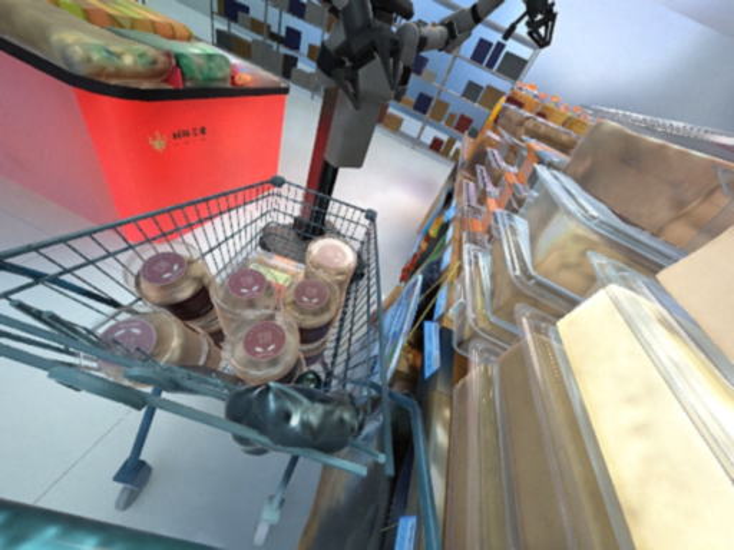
The food packaging at (103, 50) is at a depth of eighty-three centimetres.
Between the point at (329, 85) and the point at (16, 354), the one that lies farther from the camera is the point at (329, 85).
Of the two, the point at (23, 251) and the wire shopping cart at (271, 406), the farther is the point at (23, 251).
Comparing the point at (251, 288) with the point at (346, 109), the object at greater depth is the point at (346, 109).
In the depth comparison of the point at (323, 115) and the point at (145, 427), the closer one is the point at (145, 427).
The direct distance between the point at (16, 354) and the point at (329, 85) works out to ninety-eight centimetres.
The distance separating the point at (145, 427) and the point at (251, 288) is roughly fifty-two centimetres.
